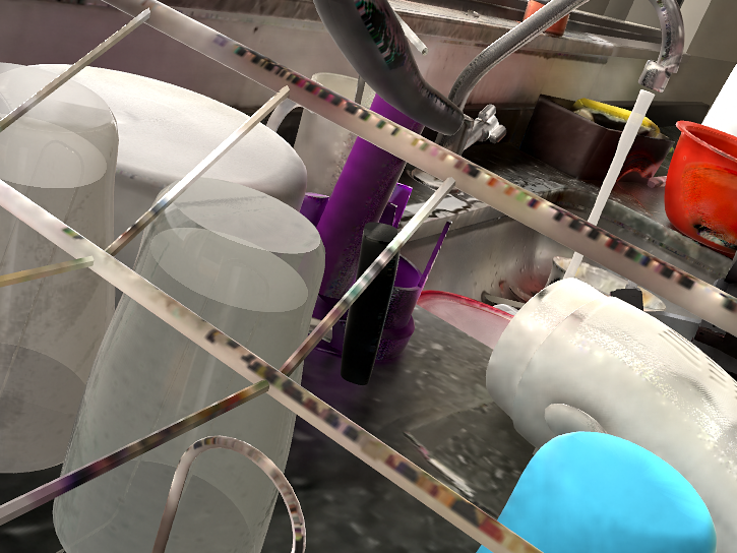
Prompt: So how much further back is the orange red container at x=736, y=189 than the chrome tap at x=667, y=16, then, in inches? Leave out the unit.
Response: 9.4

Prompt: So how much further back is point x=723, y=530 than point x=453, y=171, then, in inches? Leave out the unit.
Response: 10.1

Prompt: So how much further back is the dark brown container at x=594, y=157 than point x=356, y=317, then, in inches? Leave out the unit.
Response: 28.7

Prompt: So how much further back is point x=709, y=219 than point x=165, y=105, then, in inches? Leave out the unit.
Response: 24.2

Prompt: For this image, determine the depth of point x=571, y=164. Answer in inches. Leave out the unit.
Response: 45.5

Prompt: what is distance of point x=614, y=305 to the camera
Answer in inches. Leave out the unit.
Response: 18.6

